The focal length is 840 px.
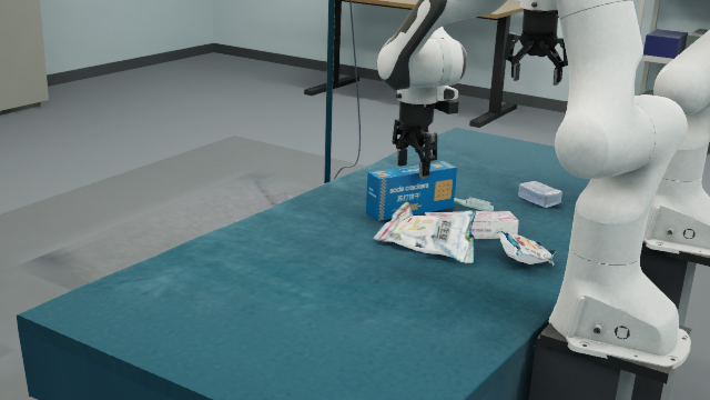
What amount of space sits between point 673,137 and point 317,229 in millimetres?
771

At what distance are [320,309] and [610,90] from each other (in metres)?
0.599

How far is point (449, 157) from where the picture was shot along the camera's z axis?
7.526 ft

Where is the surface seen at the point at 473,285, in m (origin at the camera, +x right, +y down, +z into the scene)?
(0.220, 0.158, 1.555)

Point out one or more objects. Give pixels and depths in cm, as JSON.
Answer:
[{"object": "light green brush", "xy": [478, 205], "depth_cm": 192.5}, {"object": "white snack packet", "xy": [533, 253], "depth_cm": 160.9}, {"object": "white snack bag", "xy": [422, 238], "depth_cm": 166.4}, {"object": "translucent plastic container", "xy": [531, 193], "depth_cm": 197.0}]

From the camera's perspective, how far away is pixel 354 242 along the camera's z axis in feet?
5.633

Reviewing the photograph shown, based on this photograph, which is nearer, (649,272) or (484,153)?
(649,272)

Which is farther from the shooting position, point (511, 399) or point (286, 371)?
point (511, 399)

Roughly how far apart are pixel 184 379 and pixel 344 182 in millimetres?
919

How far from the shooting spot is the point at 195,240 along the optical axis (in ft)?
5.561

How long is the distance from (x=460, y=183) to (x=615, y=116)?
0.900 meters

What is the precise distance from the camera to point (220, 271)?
5.133ft

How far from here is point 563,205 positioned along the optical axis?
6.484ft

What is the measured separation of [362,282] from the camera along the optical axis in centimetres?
154.5

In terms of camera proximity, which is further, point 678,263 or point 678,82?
point 678,263

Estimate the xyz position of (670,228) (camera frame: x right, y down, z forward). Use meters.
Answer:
(0.648, 0.058, 1.718)

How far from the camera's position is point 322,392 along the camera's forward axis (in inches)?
47.45

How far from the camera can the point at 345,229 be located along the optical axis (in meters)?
1.782
